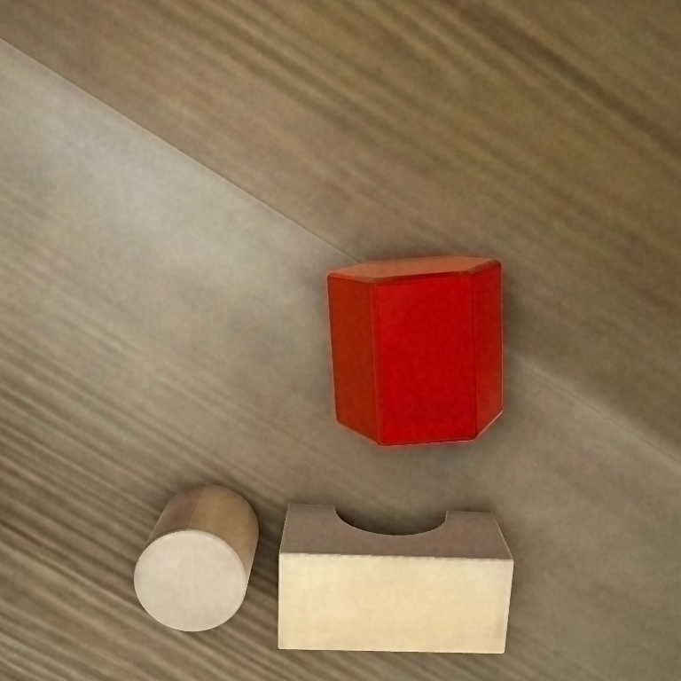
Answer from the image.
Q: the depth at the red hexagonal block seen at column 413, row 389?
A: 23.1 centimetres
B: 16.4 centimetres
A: B
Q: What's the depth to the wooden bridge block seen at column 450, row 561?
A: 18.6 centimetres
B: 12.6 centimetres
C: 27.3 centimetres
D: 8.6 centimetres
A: A
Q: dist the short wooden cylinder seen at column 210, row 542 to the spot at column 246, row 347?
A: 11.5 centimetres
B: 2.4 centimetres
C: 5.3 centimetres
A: C
